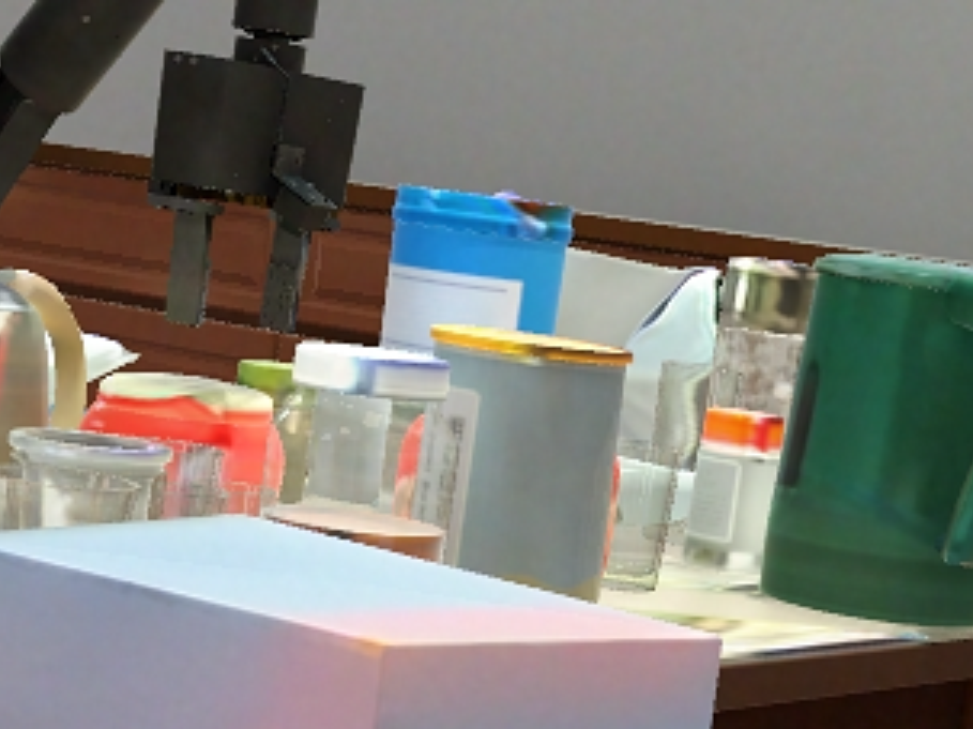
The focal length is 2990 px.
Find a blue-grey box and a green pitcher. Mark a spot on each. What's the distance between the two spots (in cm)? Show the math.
Blue-grey box: at (219, 717), depth ≈ 96.5 cm
Green pitcher: at (945, 386), depth ≈ 180.1 cm
Difference in the image plane ≈ 41.3 cm
Depth difference = 180.1 - 96.5 = 83.6 cm
Straight-line distance = √(difference in the image plane² + depth difference²) = √(41.3² + 83.6²) = 93.2 cm
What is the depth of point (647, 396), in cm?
220.7
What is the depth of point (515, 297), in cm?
216.8
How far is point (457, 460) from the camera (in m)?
1.501
